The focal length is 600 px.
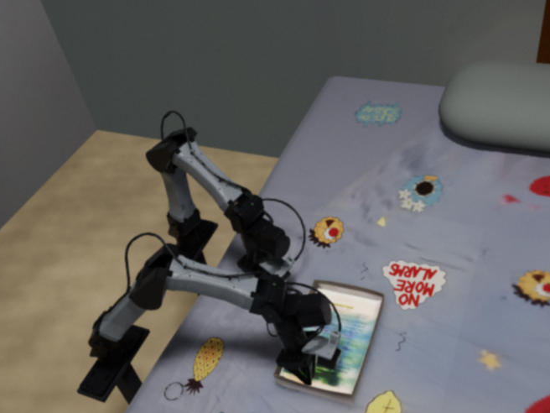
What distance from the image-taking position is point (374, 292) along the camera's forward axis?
150.6 centimetres

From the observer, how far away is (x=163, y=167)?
4.819 ft

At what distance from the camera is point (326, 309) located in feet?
4.139

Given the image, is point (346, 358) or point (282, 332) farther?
point (346, 358)

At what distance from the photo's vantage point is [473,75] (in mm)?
1894

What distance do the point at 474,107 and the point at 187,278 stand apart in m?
1.063

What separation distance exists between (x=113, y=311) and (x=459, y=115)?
1144 mm

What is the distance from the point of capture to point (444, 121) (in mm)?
1864

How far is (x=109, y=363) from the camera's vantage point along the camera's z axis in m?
1.493

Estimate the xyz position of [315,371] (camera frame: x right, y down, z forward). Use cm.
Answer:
(9.5, 38.3, 140.2)

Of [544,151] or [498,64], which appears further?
[498,64]

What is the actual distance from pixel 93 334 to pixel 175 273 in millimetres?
340

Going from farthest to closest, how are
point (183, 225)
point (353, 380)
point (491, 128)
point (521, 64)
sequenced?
1. point (521, 64)
2. point (491, 128)
3. point (183, 225)
4. point (353, 380)

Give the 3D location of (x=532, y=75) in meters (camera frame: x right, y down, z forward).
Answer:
(0.790, -0.400, 1.828)

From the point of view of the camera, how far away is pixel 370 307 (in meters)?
1.506

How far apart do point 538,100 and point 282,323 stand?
1050 millimetres

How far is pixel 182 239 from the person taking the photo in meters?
1.723

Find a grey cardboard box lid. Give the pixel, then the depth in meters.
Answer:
[339, 395], 1.321 meters
